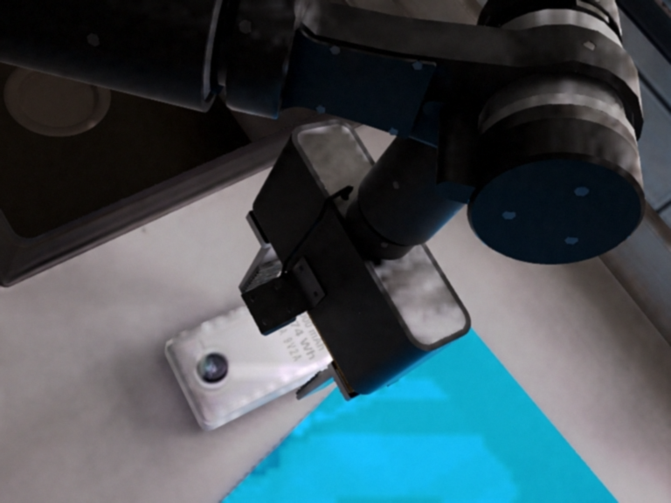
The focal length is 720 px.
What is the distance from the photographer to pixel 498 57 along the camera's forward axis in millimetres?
241

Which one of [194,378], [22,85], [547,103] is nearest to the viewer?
[547,103]

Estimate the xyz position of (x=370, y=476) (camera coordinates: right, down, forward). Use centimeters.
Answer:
(2.5, 16.1, 51.6)

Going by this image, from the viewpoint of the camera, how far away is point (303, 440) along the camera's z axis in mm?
515

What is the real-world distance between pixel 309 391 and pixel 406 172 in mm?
200

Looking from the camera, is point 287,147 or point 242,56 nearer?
point 242,56

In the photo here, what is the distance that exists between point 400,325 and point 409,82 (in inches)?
6.15

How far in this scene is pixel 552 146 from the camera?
0.711 ft

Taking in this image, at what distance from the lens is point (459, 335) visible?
38.3cm

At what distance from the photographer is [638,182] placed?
22.0cm

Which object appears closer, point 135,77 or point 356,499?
point 135,77

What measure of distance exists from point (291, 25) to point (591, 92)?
0.100m

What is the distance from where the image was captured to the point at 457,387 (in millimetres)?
564

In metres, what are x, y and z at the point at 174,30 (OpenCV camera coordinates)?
(-0.051, -0.070, 0.228)

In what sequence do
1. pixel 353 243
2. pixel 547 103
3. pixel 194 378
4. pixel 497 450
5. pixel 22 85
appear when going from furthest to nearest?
1. pixel 22 85
2. pixel 497 450
3. pixel 194 378
4. pixel 353 243
5. pixel 547 103

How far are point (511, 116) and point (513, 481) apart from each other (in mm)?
385

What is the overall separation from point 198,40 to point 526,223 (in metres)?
0.122

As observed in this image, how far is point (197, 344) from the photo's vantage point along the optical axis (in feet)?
1.644

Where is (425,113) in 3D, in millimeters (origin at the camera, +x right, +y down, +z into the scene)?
(32, -50, 260)

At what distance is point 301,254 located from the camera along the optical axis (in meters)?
0.426

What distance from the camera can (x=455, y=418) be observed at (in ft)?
1.811

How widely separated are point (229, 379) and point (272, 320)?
0.316 ft

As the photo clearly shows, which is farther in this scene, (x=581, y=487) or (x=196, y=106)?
(x=581, y=487)
